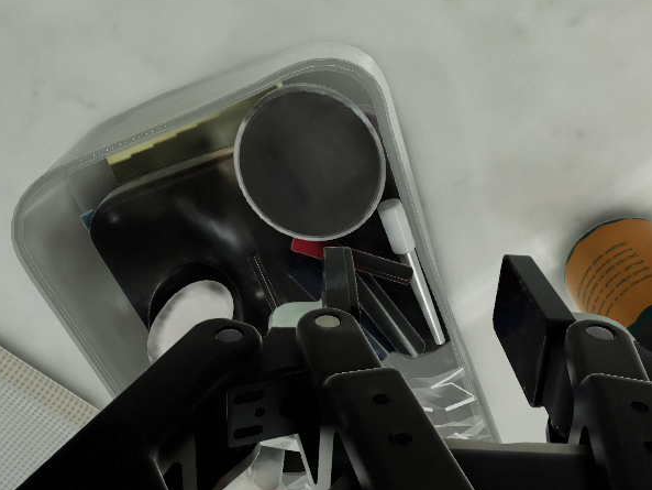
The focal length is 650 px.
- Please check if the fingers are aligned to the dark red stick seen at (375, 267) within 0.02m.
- No
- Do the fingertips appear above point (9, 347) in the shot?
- Yes
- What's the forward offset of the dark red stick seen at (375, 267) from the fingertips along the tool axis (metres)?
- 0.07m
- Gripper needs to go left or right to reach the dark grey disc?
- Left
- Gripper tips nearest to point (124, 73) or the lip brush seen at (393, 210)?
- The lip brush seen at (393, 210)
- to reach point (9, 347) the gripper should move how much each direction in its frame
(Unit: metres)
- Left 0.18m, then down 0.09m, then forward 0.11m
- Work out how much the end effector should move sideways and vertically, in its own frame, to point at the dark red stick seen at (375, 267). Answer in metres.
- Left 0.01m, then down 0.03m
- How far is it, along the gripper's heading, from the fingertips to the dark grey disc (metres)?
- 0.07m
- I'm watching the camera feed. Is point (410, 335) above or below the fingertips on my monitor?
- Below
